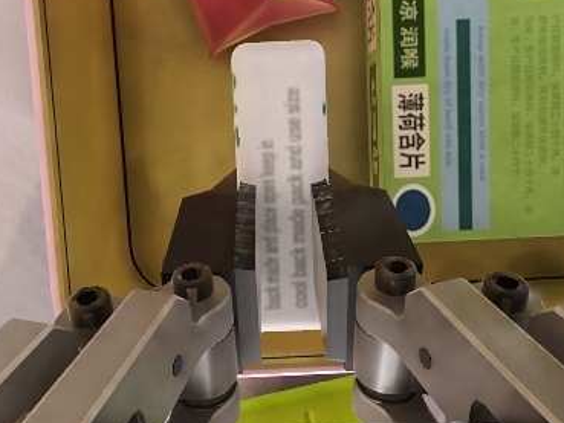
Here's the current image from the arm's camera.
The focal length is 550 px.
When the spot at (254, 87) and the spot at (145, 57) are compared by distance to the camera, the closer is the spot at (254, 87).
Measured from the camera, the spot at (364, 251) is 8.5 centimeters away.
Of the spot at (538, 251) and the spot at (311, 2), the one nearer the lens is the spot at (311, 2).
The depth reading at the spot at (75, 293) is 6.9 centimeters.
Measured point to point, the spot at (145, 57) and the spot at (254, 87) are 10.4 centimeters apart.
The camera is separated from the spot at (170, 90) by 19.4 centimeters.
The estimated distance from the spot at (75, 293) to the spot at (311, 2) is 13.1 centimeters.
